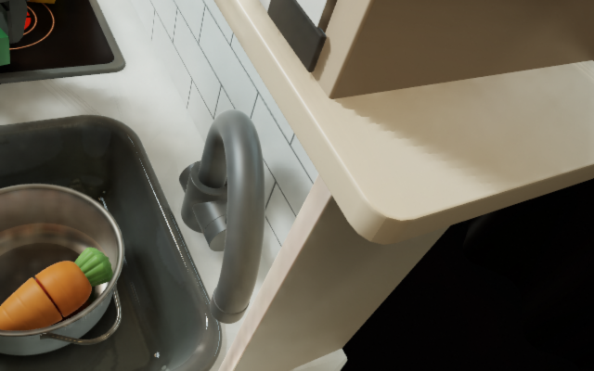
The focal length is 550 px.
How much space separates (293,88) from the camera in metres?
0.137

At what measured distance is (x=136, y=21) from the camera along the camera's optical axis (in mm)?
560

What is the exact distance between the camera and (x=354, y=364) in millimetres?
993

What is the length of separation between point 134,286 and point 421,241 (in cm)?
25.6

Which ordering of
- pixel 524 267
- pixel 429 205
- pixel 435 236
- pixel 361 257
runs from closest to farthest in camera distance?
pixel 429 205 → pixel 361 257 → pixel 435 236 → pixel 524 267

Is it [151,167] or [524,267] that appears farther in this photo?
[524,267]

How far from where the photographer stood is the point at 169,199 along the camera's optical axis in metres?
0.431

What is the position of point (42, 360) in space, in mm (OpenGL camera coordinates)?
(-179, -123, -386)

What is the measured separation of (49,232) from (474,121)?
0.390 meters

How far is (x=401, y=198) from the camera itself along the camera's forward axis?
0.402 feet

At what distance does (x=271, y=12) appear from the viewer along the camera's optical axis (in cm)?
14.9

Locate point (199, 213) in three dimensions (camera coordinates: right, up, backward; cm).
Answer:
(-7.0, -2.0, -39.3)

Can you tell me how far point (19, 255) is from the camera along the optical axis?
1.403 ft

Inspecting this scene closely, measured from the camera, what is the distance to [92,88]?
48.4cm

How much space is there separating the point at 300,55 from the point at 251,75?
0.242m

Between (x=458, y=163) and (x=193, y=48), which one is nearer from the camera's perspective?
(x=458, y=163)

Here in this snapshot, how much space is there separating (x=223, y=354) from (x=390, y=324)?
756mm
